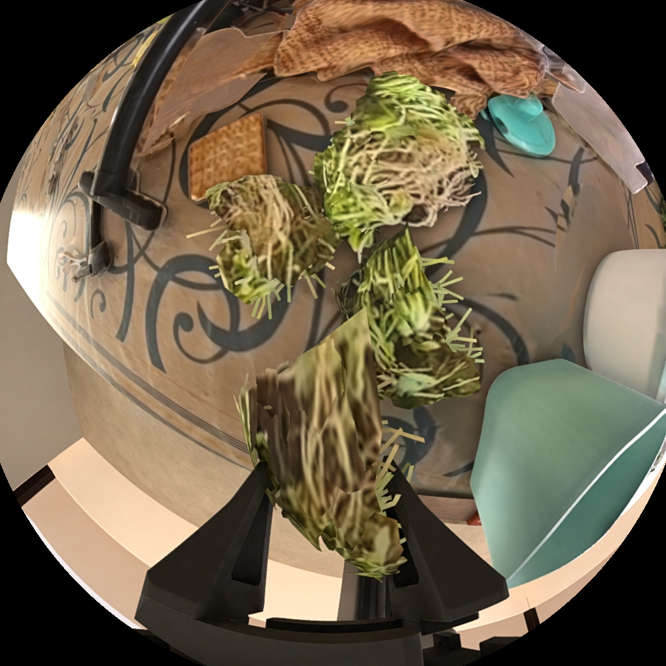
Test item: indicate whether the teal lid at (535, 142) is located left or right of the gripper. Going by the photo, right.
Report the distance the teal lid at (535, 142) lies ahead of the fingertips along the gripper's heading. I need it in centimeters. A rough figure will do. Still 9 cm.
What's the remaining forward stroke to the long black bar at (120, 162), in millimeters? That'd be 97 mm.
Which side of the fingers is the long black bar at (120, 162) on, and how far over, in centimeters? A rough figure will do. Close to 16 cm left.
